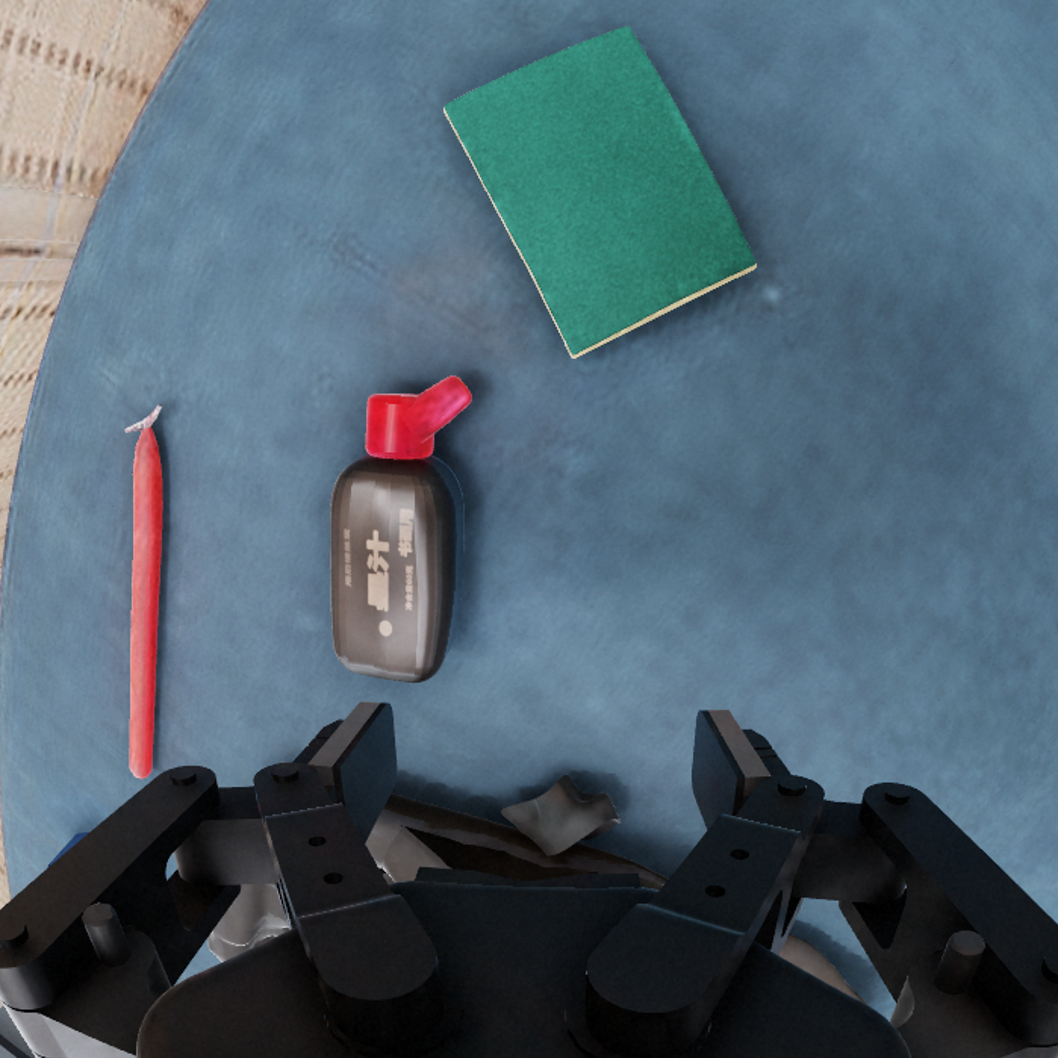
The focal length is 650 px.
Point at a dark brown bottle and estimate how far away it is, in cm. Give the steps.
Position in the image: (395, 616)
Edges: (330, 568), (463, 568)
Size in pixels = 463 - 330 = 133 px
Physical size ≈ 4.9 cm
Distance = focal length · physical size / size in pixels = 650 · 4.9 / 133 = 23.9 cm
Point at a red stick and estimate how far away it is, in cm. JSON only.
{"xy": [144, 690], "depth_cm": 26.2}
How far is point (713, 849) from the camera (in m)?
0.078
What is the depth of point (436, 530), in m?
0.214
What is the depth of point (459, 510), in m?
0.227
